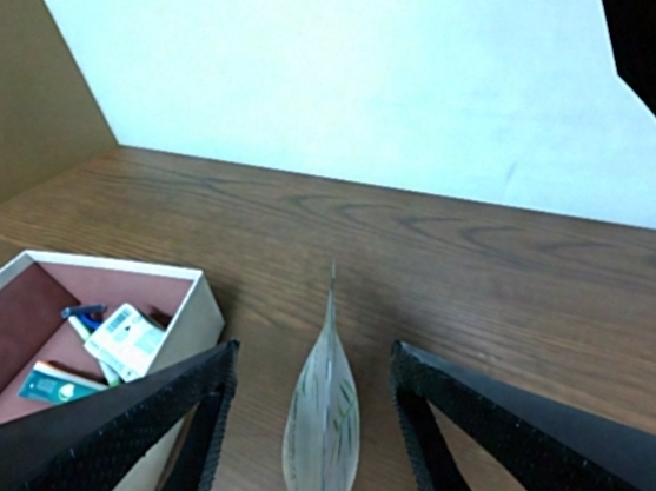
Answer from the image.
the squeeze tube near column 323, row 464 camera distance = 4.9 cm
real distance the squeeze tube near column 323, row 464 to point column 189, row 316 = 20.6 cm
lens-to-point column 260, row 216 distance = 44.9 cm
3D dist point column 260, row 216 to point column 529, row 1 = 43.1 cm
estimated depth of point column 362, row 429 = 23.0 cm
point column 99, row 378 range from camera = 23.7 cm
